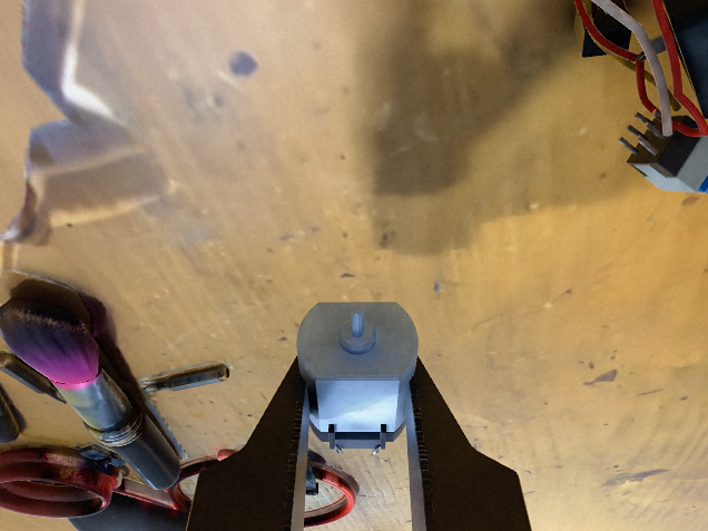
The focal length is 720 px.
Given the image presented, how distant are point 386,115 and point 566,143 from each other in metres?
0.034

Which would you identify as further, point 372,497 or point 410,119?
point 372,497

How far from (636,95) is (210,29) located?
0.073 m

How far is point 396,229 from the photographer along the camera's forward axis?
0.509ft

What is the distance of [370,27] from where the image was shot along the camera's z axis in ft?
0.375

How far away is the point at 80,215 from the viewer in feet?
0.495

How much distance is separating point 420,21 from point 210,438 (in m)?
0.174

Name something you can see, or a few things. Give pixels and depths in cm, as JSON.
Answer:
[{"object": "small silver motor", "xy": [381, 357], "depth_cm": 11.7}, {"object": "red trim ring", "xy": [321, 519], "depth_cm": 30.5}, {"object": "pink bristled brush", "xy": [116, 424], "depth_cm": 20.7}]

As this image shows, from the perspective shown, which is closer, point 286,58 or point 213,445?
point 286,58

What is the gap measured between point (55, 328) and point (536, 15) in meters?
0.125

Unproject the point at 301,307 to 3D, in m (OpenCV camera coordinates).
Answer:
(-0.013, 0.011, 0.180)

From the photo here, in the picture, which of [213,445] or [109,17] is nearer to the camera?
[109,17]

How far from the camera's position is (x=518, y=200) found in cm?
14.8

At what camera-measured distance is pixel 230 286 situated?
0.172 m

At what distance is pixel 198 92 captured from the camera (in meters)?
0.125

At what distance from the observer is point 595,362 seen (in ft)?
0.667

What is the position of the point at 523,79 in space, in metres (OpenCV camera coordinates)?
(0.029, -0.031, 0.123)

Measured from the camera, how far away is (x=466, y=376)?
8.28 inches
